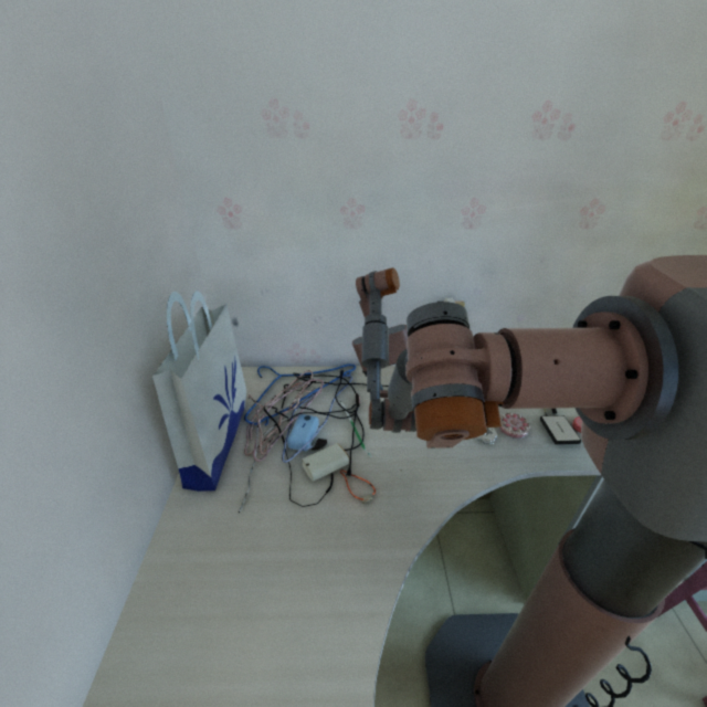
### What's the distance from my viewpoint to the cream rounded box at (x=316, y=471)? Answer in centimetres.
95.3 centimeters

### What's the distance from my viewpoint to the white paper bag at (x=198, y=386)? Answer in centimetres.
83.1 centimeters

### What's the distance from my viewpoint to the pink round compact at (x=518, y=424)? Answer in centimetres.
109.9 centimeters

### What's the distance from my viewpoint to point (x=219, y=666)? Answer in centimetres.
66.1 centimeters

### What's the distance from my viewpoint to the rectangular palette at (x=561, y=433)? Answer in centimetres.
108.6 centimeters

